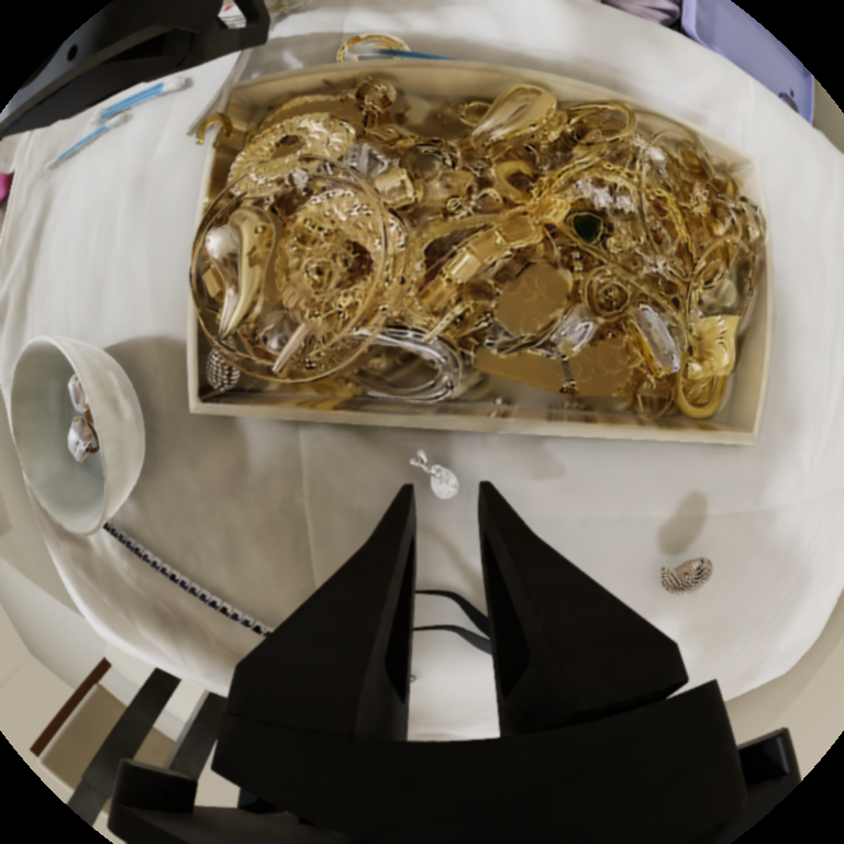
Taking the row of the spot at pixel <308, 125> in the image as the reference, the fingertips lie below it.
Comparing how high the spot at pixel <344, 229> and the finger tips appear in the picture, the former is higher.
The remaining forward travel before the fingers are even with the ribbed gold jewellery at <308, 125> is 4.5 cm.
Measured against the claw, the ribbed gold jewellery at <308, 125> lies left.
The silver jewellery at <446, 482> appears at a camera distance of 11.7 cm.
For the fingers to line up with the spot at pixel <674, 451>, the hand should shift 9.6 cm to the right.
